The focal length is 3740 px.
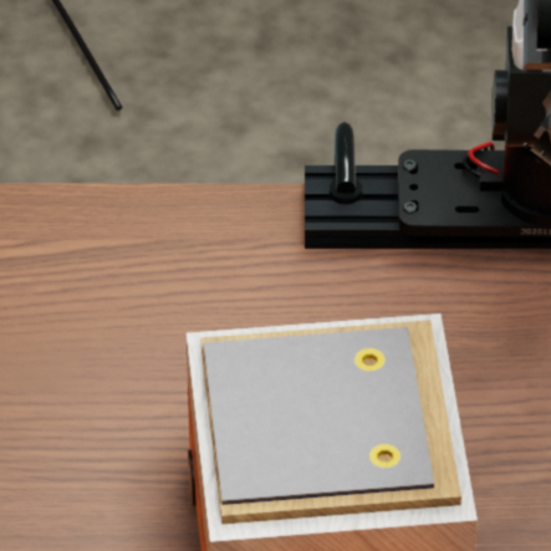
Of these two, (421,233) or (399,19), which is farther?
(399,19)

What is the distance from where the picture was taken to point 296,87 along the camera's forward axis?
364.7 cm

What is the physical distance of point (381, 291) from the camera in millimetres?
2460

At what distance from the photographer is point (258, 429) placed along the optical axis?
7.230 ft

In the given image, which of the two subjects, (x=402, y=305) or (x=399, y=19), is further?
(x=399, y=19)

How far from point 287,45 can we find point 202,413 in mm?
1493

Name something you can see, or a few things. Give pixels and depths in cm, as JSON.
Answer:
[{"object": "panel", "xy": [280, 389], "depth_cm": 222.5}]

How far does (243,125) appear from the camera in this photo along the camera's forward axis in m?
3.612

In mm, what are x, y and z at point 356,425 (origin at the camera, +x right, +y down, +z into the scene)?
(48, 89, 2205)

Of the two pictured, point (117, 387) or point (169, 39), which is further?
point (169, 39)

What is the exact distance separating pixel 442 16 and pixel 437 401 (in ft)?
5.018

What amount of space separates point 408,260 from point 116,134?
115.7 cm

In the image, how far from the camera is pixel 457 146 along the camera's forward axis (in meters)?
3.592

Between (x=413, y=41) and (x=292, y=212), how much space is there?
3.946 ft

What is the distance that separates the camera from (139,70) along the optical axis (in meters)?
3.665

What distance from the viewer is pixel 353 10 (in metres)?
3.722

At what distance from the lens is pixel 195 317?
244.4 centimetres

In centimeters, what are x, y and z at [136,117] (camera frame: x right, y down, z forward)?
(-13.5, -15.3, 362.0)
